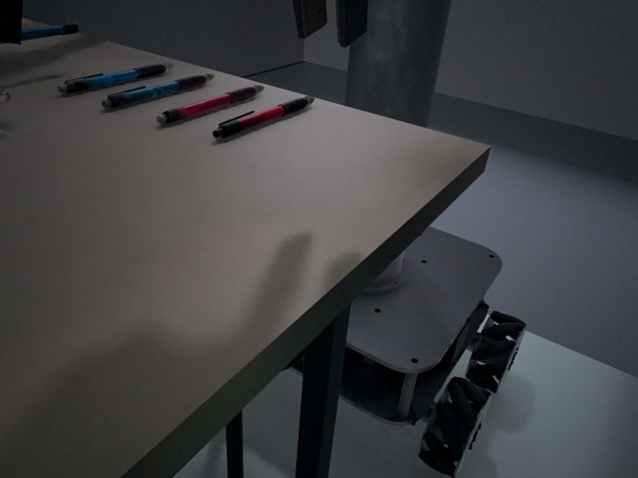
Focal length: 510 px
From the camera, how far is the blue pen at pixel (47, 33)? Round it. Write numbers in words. fifty-two centimetres
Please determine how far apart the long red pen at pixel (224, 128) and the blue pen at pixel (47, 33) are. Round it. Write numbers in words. twenty-five centimetres
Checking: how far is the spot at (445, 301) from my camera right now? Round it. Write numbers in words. one hundred four centimetres
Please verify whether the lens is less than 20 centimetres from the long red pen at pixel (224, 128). no
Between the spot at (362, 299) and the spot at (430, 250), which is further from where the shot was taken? the spot at (430, 250)
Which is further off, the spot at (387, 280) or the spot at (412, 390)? the spot at (387, 280)
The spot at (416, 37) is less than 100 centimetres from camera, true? yes
